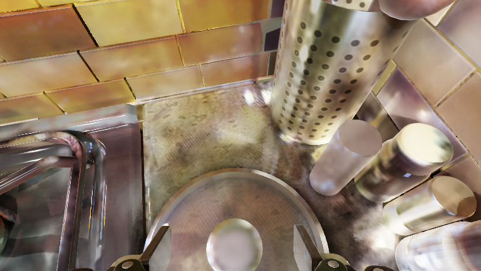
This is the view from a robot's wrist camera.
If the end effector should aim straight at the spice jar seen at (433, 248), what in-plane move is needed (centimetres)? Roughly is fine.
Answer: That's 16 centimetres right and 3 centimetres down.
The stove grate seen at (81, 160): offset from the fingertips, in the hand frame (centimetres)? Roughly is fine.
Answer: Looks like 18 centimetres left, 3 centimetres up and 11 centimetres forward.
Tell me whether point (63, 142) is above or below the gripper axis in the wrist view, and how far. I need it in centimetres. Roughly is fine.
Answer: Looks like 4 centimetres up.
What about the shiny jar seen at (376, 184), within 40 centimetres of the jaw tips?
Answer: Yes
Should the end effector go left or right so it's aligned with the shiny shaker seen at (401, 217)?
Answer: Going by the photo, right.
As seen by the hand camera, should the hand move up or down to line up on the salt shaker seen at (326, 175)?
Answer: The gripper should go up.
Quick one: is the salt shaker seen at (326, 175) leftward of the tool tip?
Answer: No
Am I, at my fingertips, closer than 50 centimetres to point (423, 120)?
Answer: Yes
